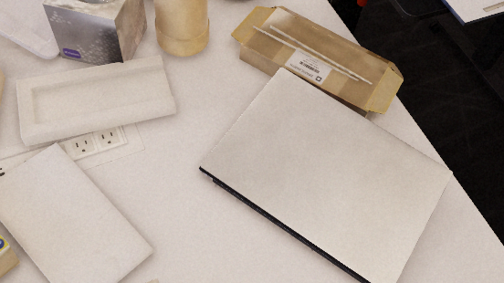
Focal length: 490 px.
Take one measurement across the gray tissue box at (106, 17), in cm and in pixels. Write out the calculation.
Physical span ~ 18.9 cm
Endpoints: (43, 2), (147, 27)
Span in pixels = sqrt((147 - 43)**2 + (27 - 2)**2) = 107 px
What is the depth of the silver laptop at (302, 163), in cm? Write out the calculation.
Physical span ~ 34.2 cm
Endpoints: (235, 122), (420, 235)
Span in pixels = sqrt((420 - 235)**2 + (235 - 122)**2) = 217 px
Depth = focal length * physical span / span in pixels = 490 * 34.2 / 217 = 77.2 cm
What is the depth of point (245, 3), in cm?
101.7
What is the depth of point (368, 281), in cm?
71.5
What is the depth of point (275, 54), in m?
0.892
